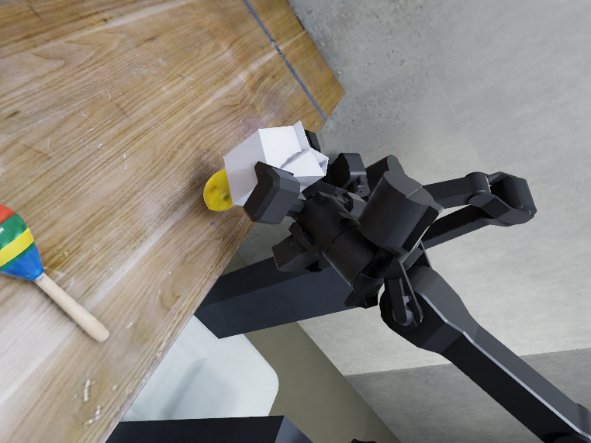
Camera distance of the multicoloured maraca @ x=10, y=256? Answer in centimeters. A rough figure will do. about 38 centimeters
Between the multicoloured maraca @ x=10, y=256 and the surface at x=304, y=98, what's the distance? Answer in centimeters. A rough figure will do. about 79 centimeters
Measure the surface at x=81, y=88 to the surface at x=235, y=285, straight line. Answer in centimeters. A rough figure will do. about 74 centimeters
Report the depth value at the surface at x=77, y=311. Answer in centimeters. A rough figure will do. about 43 centimeters
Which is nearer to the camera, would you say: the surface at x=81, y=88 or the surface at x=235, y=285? the surface at x=81, y=88
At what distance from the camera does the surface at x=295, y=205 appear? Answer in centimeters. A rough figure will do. about 46 centimeters
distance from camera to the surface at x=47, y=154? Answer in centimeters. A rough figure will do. about 48 centimeters
